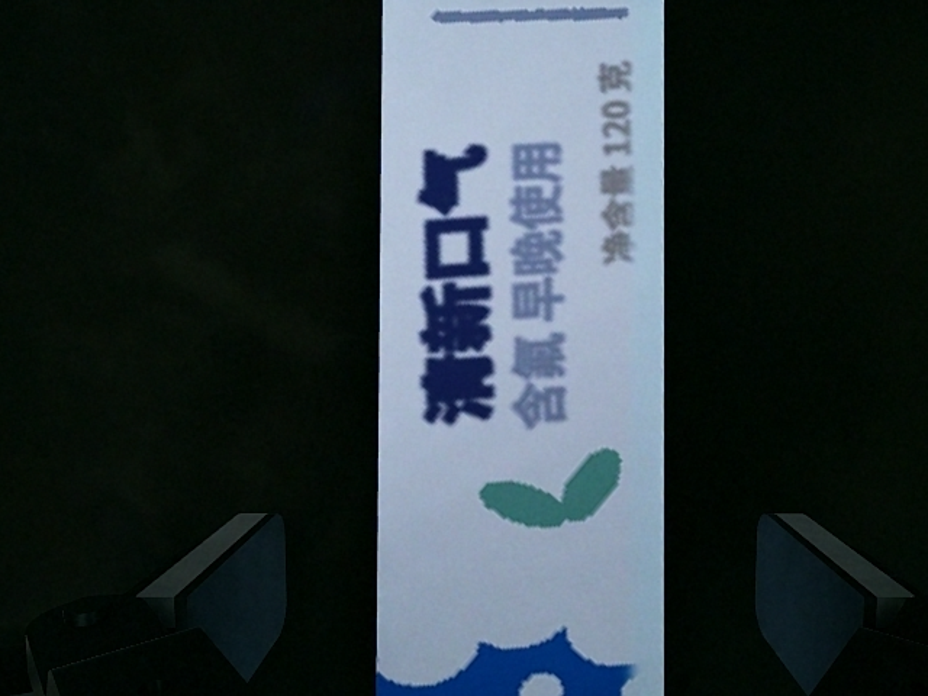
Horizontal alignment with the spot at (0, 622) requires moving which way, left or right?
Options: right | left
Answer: left
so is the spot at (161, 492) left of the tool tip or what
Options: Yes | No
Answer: Yes
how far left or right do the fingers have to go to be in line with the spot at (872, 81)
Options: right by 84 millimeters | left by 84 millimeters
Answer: right by 84 millimeters
